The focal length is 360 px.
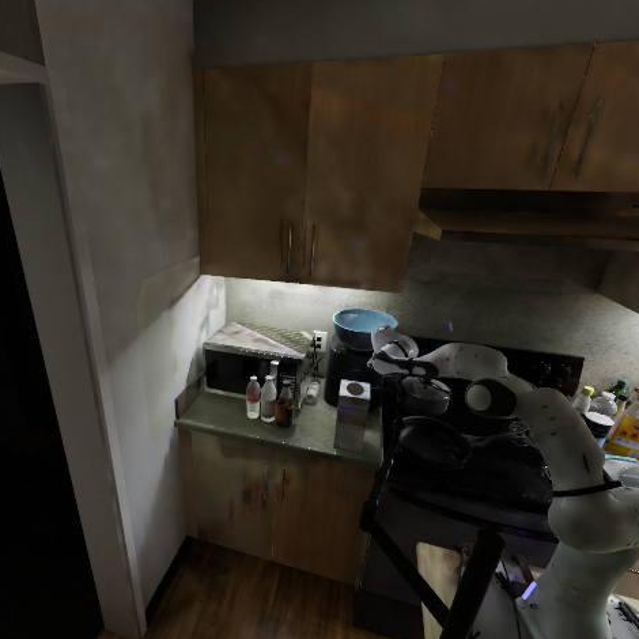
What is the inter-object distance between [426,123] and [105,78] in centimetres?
98.7

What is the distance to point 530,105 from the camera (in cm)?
128.9

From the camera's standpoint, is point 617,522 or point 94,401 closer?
point 617,522

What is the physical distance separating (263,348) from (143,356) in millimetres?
563

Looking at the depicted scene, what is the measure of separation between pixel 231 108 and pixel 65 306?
95.4cm

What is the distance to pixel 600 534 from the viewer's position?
2.672 feet

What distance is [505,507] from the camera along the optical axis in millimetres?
1317

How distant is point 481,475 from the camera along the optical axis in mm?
1371

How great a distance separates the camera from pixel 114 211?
38.29 inches

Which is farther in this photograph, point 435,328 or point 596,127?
point 435,328

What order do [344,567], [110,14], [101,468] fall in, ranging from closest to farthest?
[110,14] < [101,468] < [344,567]

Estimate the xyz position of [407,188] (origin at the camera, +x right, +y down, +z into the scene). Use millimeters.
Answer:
(273, -455, 1394)

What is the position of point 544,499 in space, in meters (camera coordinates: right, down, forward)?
(0.691, 0.591, 1.302)

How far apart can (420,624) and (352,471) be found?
716 mm

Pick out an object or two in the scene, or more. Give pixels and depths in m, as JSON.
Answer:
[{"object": "cabinet door", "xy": [248, 509], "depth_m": 1.634}]

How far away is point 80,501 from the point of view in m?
1.129

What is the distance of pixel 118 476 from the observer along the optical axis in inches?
43.46

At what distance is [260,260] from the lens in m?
1.533
